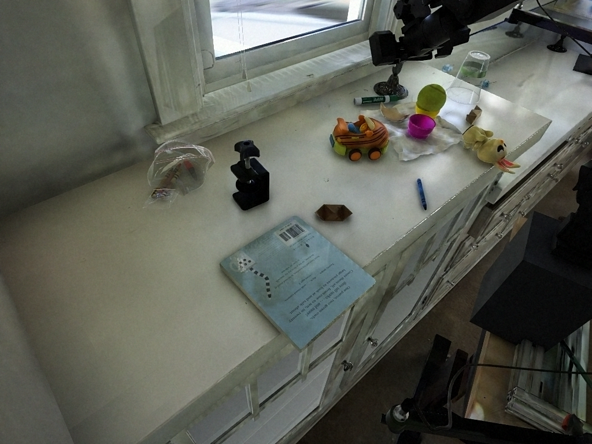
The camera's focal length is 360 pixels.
Operator: Which has the lower depth value, the light blue book located at x=310, y=287 or the clear plastic bag located at x=192, y=167?
Robot: the light blue book
Operator: What is the depth value of the orange tiger toy car located at x=377, y=140?
Robot: 29in
Operator: which is deeper the point at x=448, y=77 or the yellow bunny toy located at x=495, y=152
Robot: the point at x=448, y=77
Operator: The clear container located at x=470, y=76 is how far from the camera?
Robot: 36in
Operator: what's the real distance the clear plastic bag located at x=192, y=167 to the clear container located at x=470, y=76
Robot: 29in
Operator: Depth of the black clamp located at x=257, y=188 from the viewer?
Robot: 25in
